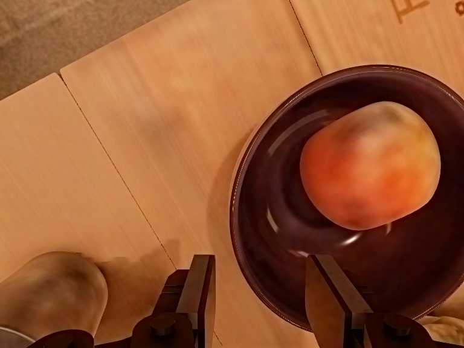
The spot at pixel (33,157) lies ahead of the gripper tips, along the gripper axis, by 0.116 m.
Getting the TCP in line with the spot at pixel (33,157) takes 0.136 m to the left and 0.029 m up.
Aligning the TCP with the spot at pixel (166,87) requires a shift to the left.
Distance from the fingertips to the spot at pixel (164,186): 0.138 m.
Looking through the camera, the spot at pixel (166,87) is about 0.223 m away.
